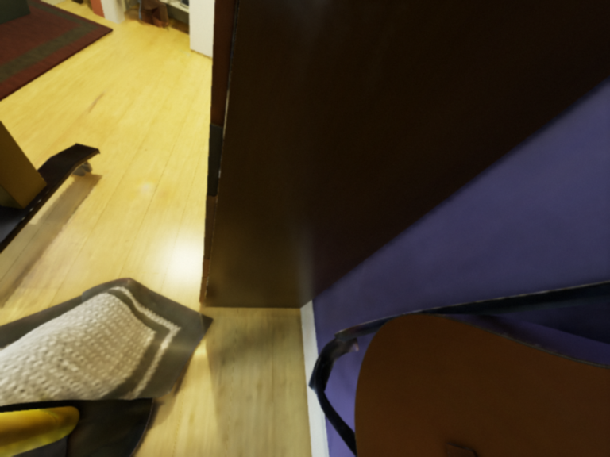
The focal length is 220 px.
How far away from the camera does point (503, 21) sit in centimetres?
19.1

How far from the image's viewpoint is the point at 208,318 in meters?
0.780

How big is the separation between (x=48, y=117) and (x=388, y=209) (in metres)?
1.548

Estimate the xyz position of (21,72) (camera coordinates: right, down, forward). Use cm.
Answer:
(-139.9, -77.1, 106.3)

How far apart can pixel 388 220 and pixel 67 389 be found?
28.89 inches

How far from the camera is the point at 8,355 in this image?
0.423m

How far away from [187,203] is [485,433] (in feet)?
3.718

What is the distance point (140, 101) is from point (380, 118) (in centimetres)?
161.4

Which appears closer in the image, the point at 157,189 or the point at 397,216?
the point at 397,216

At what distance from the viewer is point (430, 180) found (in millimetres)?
350

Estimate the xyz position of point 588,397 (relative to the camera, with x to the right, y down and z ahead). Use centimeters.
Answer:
(18.1, 10.8, 13.8)

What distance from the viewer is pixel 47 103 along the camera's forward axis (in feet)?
3.395

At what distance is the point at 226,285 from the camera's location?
0.642 meters

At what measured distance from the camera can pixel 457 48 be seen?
20.4 cm

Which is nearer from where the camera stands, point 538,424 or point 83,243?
point 538,424

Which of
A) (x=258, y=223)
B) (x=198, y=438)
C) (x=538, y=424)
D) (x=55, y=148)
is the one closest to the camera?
(x=538, y=424)

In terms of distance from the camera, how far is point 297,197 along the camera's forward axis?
355 mm

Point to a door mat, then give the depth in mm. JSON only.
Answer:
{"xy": [44, 354], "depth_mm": 443}
